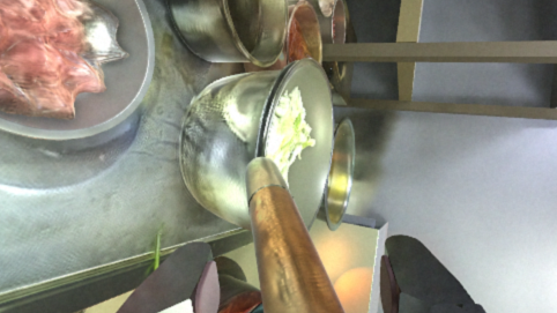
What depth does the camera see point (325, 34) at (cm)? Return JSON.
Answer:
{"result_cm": 67.4}
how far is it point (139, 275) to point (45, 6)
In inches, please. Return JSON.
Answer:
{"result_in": 11.7}
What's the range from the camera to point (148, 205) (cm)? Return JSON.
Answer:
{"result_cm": 39.0}
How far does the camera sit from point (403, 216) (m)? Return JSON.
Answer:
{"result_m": 0.961}
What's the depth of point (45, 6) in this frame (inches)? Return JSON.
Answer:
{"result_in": 9.6}
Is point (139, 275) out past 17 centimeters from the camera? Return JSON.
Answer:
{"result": true}
